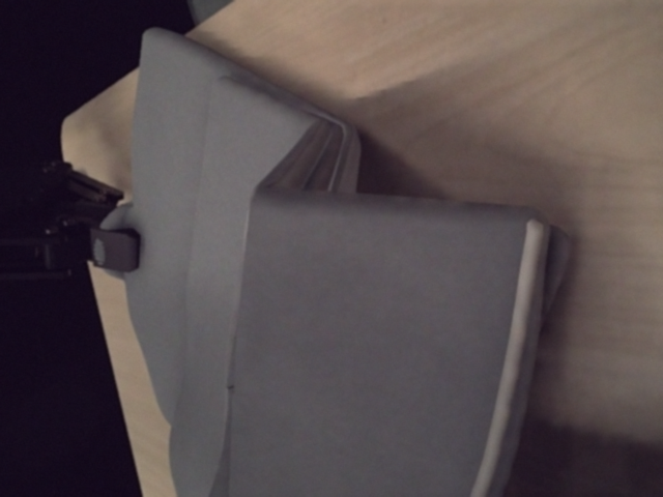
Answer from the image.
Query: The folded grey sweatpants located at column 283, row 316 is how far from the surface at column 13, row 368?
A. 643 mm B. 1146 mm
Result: B.
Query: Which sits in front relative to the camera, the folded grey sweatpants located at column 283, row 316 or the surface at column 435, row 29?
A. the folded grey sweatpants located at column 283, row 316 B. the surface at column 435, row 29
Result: A.
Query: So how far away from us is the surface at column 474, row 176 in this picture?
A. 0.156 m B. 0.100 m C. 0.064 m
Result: A.
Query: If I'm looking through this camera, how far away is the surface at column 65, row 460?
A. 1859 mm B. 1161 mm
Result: B.
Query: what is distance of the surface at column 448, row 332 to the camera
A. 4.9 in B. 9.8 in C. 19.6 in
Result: A.
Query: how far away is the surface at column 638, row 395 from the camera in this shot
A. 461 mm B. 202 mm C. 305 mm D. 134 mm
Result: D.
